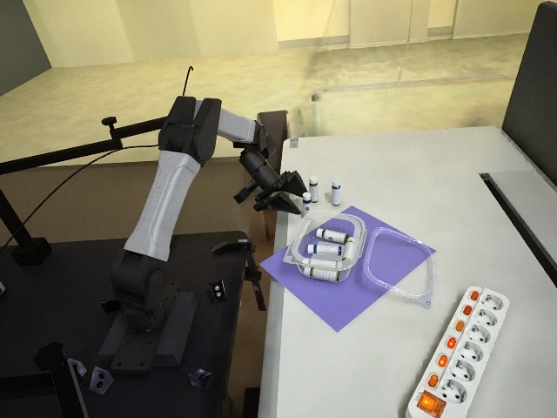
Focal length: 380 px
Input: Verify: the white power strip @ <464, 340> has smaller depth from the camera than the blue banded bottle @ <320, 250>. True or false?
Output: True.
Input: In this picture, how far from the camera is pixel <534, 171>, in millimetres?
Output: 1104 millimetres.
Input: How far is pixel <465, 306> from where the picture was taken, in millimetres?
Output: 718 millimetres.
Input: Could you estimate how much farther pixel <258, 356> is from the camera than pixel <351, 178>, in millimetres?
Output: 343 millimetres.
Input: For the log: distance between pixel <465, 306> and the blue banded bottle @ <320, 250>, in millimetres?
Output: 322 millimetres.
